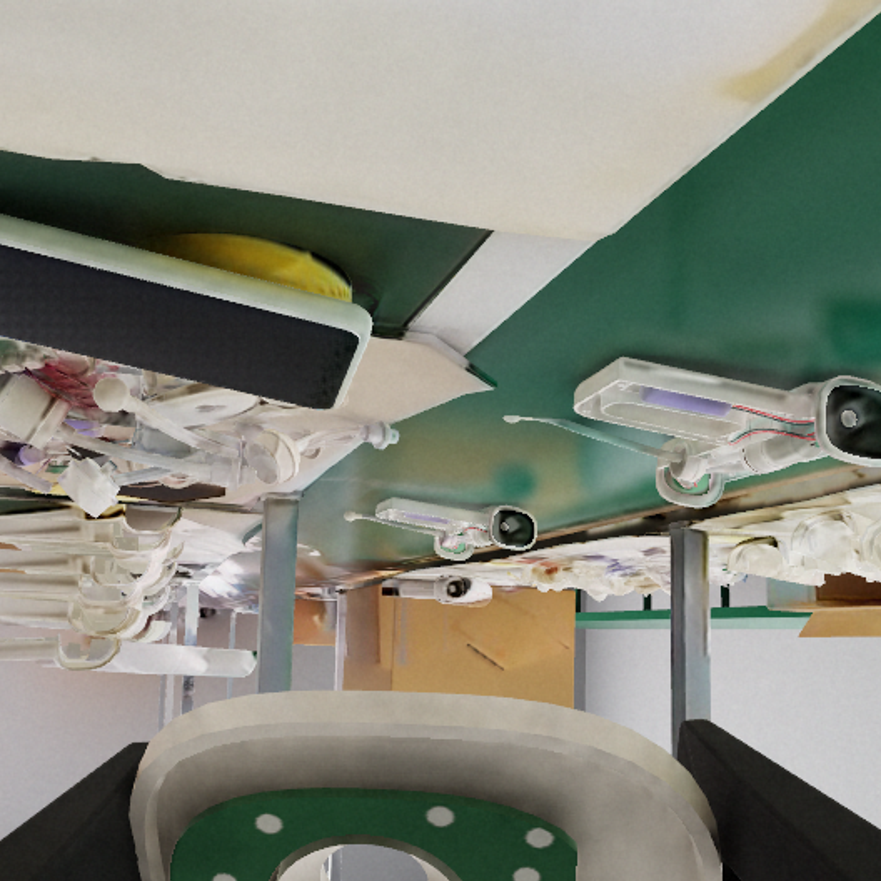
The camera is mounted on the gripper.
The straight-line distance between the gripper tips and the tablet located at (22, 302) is 0.29m.
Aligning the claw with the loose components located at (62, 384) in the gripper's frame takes 0.17m to the left and 0.09m down.
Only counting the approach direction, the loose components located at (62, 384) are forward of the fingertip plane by 0.38m.
